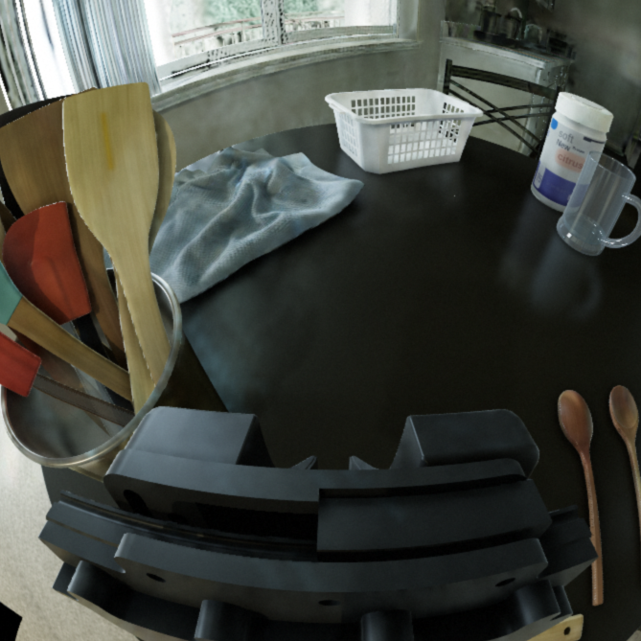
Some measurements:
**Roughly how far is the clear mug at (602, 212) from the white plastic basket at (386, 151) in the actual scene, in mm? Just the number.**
377

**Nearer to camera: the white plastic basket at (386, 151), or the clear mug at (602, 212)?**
clear mug

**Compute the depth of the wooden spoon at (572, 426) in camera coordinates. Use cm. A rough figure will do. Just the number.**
26

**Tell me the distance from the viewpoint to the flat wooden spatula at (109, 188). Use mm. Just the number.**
165

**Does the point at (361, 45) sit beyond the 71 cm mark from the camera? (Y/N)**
Y

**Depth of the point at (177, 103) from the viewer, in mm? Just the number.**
774

